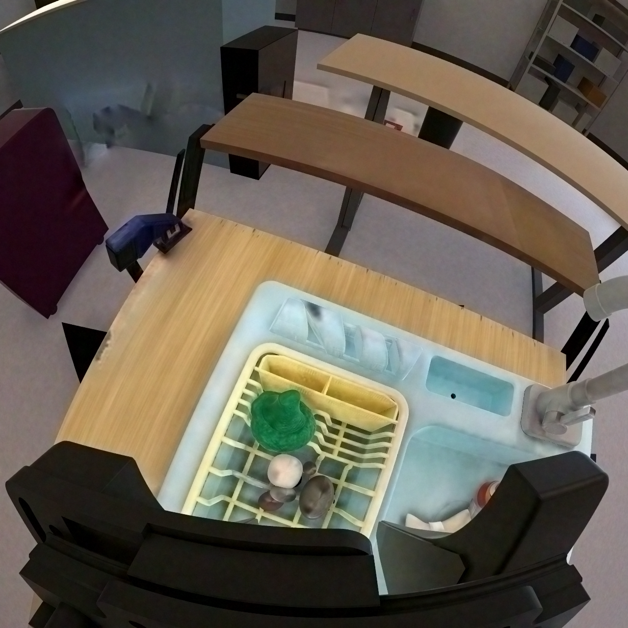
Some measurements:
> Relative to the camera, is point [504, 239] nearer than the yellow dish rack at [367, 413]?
No.
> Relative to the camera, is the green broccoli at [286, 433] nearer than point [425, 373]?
Yes.
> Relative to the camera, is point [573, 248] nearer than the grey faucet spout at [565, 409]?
No.
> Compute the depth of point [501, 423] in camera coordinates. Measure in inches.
Roughly 10 in.
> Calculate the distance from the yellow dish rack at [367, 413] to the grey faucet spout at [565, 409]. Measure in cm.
Roughly 18 cm.
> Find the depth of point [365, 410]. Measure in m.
Roughly 0.23 m.
